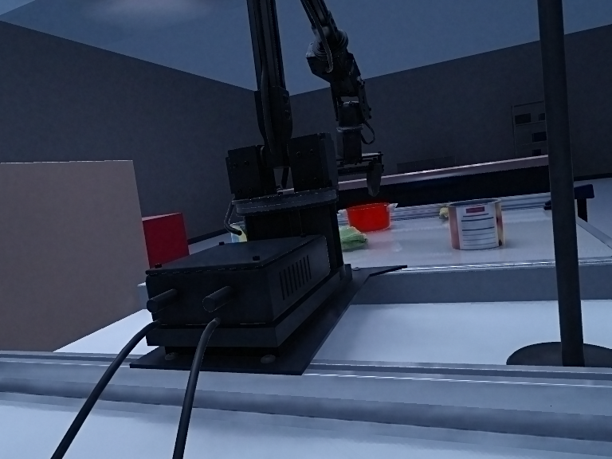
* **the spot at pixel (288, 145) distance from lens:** 372 mm.
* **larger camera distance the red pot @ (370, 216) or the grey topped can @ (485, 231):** The red pot.
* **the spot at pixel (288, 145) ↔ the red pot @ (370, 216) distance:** 465 mm.
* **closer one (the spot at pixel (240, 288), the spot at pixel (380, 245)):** The spot at pixel (240, 288).
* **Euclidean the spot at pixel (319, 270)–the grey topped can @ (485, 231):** 297 mm.
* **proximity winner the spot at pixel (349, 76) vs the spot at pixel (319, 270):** The spot at pixel (319, 270).
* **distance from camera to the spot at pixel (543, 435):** 202 mm.
